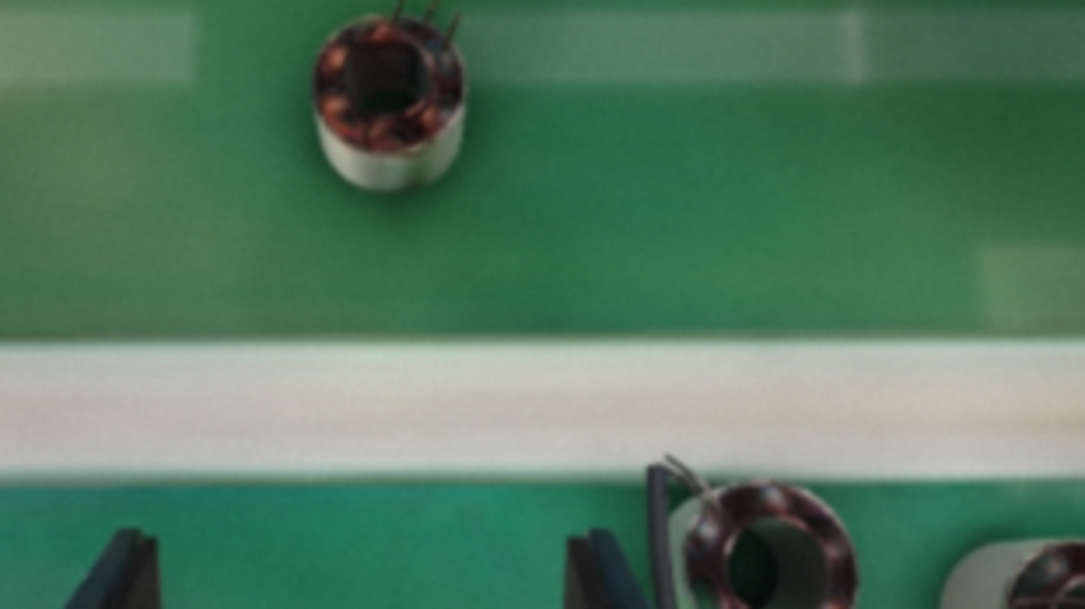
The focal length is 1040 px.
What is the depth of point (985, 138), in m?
0.330
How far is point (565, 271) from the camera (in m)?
0.319
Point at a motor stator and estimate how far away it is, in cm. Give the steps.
Pixel: (435, 124)
Edges: (388, 14), (388, 192)
Size in pixels = 192 - 14 = 178 px
True size ≈ 5.2 cm
Depth = focal length × true size / size in pixels = 1040 × 5.2 / 178 = 30.4 cm
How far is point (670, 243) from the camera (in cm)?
32.1
